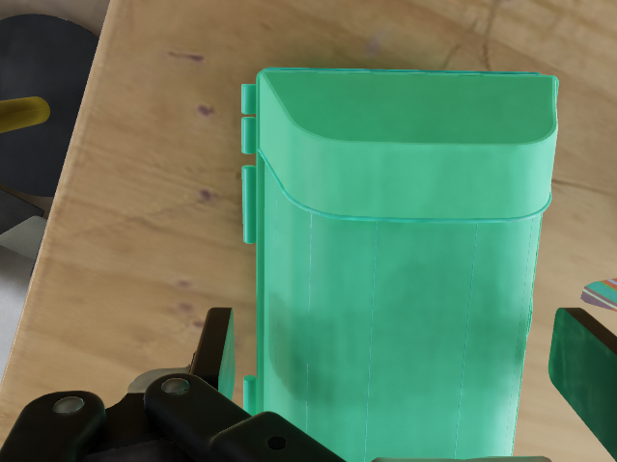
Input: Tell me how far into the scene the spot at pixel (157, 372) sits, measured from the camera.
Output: The spot at pixel (157, 372) lies at roughly 0.125 m from the camera.
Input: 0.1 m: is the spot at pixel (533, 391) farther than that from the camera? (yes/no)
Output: Yes.
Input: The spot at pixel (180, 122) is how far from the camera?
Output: The camera is separated from the spot at pixel (180, 122) by 0.216 m.
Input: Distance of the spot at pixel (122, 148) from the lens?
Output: The distance between the lens and the spot at pixel (122, 148) is 0.218 m.
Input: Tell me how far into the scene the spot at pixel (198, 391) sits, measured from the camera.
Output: Seen from the camera, the spot at pixel (198, 391) lies at a depth of 0.108 m.
